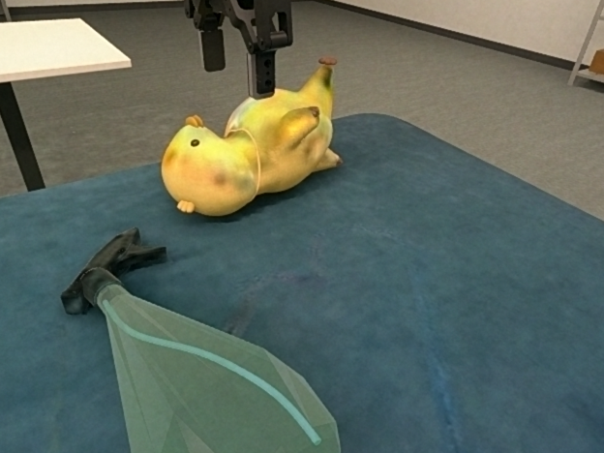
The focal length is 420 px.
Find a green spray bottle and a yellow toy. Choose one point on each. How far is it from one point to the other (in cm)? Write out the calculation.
Green spray bottle: pixel (212, 390), depth ≈ 19.0 cm
Yellow toy: pixel (191, 166), depth ≈ 38.7 cm
Gap across the image ≈ 13.4 cm
Depth gap = 38.7 - 19.0 = 19.7 cm
Straight-line distance = sqrt(gap across the image^2 + depth gap^2) = sqrt(13.4^2 + 19.7^2) = 23.8 cm
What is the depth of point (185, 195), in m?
0.398
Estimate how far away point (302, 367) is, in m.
0.297
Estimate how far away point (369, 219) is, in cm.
45.3
